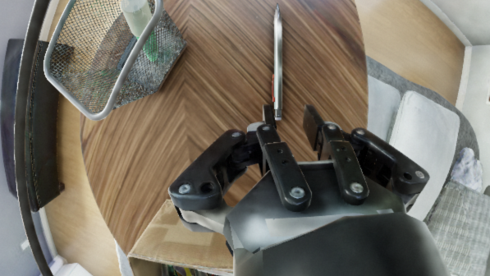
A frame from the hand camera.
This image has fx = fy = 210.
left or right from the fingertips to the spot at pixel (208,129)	Left.
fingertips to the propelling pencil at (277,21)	11 centimeters.
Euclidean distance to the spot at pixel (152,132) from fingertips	16 centimeters.
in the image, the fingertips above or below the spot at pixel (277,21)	Below.
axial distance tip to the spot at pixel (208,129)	5 centimeters.
